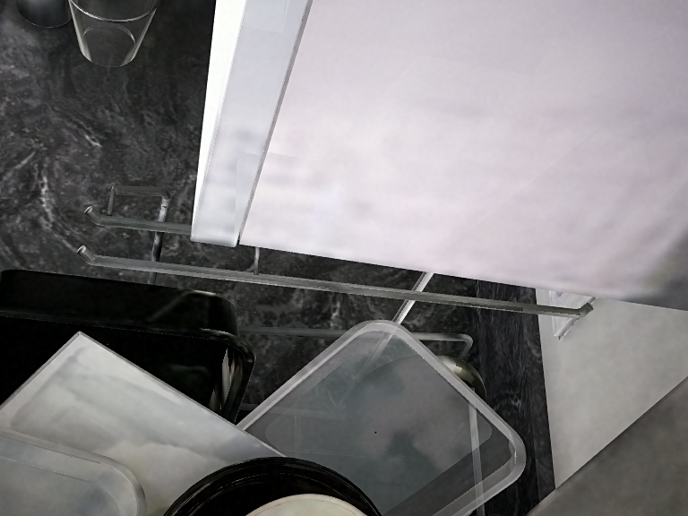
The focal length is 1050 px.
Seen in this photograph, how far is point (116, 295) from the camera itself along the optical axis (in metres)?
0.65

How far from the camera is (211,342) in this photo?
0.73m

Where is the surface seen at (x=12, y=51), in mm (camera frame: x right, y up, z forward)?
(-327, 204, 1039)

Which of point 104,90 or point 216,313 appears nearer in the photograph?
point 216,313

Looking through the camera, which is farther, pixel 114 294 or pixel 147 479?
pixel 147 479

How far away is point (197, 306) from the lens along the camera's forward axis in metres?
0.66

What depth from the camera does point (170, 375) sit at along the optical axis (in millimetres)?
766

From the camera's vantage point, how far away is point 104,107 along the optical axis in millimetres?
1030

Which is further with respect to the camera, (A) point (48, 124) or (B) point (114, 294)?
(A) point (48, 124)

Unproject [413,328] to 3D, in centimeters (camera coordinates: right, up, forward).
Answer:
(6.5, -6.5, 98.0)

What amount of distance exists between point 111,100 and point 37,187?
0.13 metres

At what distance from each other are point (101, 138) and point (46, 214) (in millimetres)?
103

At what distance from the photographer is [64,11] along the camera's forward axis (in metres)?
1.05

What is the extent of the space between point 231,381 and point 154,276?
3.74 inches

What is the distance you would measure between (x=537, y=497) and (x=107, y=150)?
0.51 meters

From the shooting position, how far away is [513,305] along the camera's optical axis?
23.39 inches

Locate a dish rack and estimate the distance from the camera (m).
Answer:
(101, 261), 0.539 m

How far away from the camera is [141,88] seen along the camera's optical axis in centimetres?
105.4
